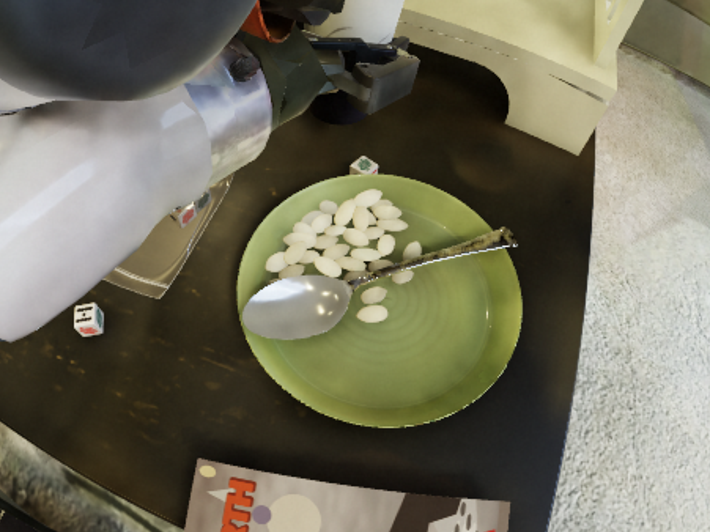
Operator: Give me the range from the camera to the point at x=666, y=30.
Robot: About 120.8cm.
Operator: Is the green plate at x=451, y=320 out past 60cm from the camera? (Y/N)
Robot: N.
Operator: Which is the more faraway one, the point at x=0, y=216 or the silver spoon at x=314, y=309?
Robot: The silver spoon at x=314, y=309.
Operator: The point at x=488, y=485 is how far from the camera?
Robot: About 25.6cm.
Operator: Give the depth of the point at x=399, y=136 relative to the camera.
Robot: About 40.5cm.
